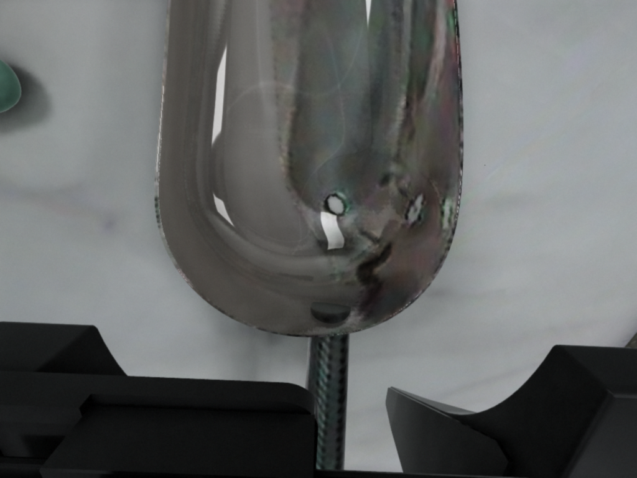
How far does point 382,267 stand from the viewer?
0.132 metres

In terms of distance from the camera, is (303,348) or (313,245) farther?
(303,348)

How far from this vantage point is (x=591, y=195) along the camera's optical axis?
6.09 inches

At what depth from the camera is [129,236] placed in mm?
131

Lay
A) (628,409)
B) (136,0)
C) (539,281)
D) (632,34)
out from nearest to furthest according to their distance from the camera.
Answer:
1. (628,409)
2. (136,0)
3. (632,34)
4. (539,281)

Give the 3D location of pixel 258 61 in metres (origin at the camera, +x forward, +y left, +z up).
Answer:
(0.109, 0.022, 0.066)

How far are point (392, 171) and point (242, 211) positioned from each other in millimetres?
68

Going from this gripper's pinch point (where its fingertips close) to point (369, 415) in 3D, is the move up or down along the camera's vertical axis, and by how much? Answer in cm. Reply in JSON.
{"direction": "down", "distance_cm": 4.3}

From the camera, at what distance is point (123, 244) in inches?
5.19

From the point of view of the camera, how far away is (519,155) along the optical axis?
140mm

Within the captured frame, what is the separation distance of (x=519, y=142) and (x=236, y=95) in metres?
0.129

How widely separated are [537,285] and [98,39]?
0.240m

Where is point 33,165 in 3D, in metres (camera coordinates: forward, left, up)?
(0.115, 0.112, 0.029)

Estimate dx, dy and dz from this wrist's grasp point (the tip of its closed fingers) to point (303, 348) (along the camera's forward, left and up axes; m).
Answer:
(0.019, 0.007, 0.015)

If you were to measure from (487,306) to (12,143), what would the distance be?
239 mm

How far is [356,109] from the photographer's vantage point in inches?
4.79

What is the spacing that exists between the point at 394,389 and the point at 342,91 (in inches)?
5.37

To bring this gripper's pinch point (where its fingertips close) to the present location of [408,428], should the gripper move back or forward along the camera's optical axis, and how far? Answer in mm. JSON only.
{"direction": "back", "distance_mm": 33}

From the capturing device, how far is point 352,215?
0.457ft

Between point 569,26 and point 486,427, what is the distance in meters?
0.156

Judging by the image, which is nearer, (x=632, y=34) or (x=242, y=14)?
(x=242, y=14)

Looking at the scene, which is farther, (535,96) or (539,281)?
(539,281)

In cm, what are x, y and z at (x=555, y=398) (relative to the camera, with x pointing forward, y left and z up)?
(5.2, -4.2, -2.8)

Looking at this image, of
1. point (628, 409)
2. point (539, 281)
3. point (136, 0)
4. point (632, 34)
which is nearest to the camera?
point (628, 409)

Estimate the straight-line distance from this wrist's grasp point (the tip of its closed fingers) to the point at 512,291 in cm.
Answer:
12.8

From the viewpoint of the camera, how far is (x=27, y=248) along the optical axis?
127mm

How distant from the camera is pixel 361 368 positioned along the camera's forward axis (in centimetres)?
18.2
